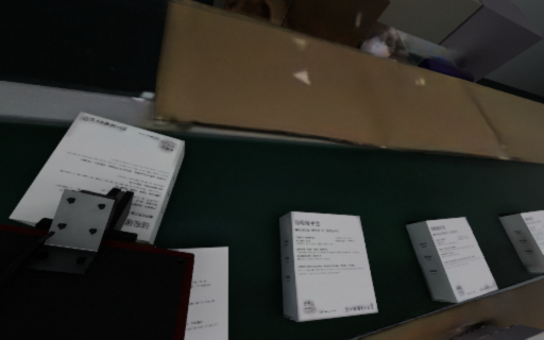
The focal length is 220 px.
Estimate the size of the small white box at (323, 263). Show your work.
Real size ~ 12.7 cm
Endpoints: (281, 268), (367, 258)
Size in the image = sqrt((367 - 281)**2 + (268 - 258)**2) = 87 px
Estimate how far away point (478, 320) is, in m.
0.399
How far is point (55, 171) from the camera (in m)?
0.233
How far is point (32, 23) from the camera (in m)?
0.334
